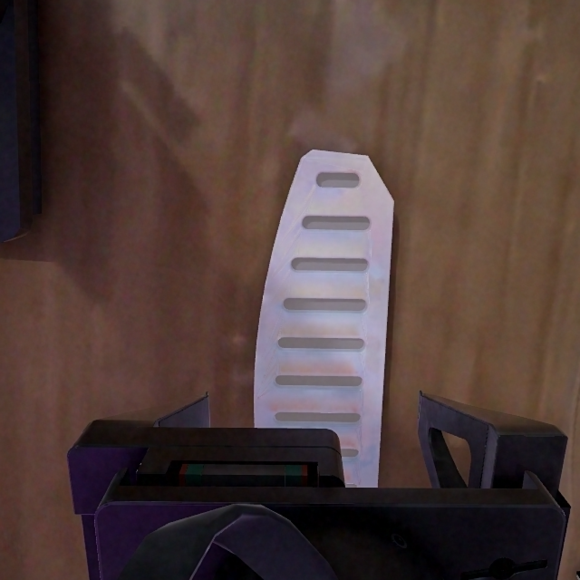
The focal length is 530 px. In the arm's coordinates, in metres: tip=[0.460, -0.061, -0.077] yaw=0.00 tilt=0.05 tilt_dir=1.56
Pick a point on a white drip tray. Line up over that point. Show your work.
White drip tray: pixel (334, 367)
Where the gripper would land: (311, 395)
Error right in the image ≈ 0.010 m
Error up in the image ≈ 0.013 m
Image right, in the arm's axes = (cos(yaw), sin(yaw)) = (cos(0.00), sin(0.00)) = (1.000, 0.000)
Image up, in the arm's axes = (-sin(yaw), cos(yaw)) = (0.000, 1.000)
Move = error right × image right + error up × image up = 0.010 × (1.000, 0.000) + 0.013 × (0.000, 1.000) = (0.010, 0.013) m
New position = tip + move = (0.460, -0.061) + (0.010, 0.013) = (0.470, -0.048) m
Length of the move = √(0.010² + 0.013²) = 0.016 m
Lined up already (within 0.02 m)? 0.016 < 0.02, so yes
